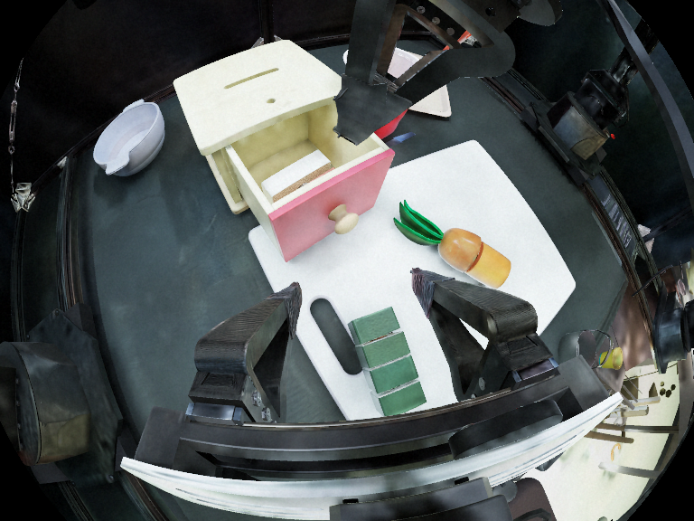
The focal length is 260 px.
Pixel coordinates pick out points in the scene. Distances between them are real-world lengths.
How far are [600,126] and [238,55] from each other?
0.609 m

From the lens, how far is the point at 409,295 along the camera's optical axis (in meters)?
0.257

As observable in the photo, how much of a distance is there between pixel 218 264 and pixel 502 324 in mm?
257

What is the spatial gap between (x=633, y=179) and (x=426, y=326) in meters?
0.705

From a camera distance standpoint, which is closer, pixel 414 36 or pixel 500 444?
pixel 500 444

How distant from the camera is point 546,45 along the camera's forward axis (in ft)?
1.209

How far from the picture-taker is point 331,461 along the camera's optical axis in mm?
69

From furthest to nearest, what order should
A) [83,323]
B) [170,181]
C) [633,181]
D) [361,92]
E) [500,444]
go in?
[633,181]
[170,181]
[83,323]
[361,92]
[500,444]

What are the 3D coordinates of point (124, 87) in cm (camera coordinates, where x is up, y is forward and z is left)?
(30.1, 26.8, 38.8)

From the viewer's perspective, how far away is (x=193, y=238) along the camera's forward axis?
258 millimetres

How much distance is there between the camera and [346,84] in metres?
0.086

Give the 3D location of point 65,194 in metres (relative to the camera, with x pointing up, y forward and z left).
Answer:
(0.104, 0.236, 0.448)

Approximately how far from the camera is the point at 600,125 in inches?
11.13

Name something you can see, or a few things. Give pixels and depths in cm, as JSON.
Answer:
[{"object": "orange toy carrot", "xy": [454, 252], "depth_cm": 24.2}, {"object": "two-handled container", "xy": [133, 155], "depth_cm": 23.9}, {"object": "green block", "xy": [389, 351], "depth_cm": 20.1}]

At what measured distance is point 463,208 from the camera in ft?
0.987

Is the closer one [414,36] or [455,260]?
[455,260]

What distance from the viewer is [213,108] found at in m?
0.186

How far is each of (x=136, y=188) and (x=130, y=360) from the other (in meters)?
0.224
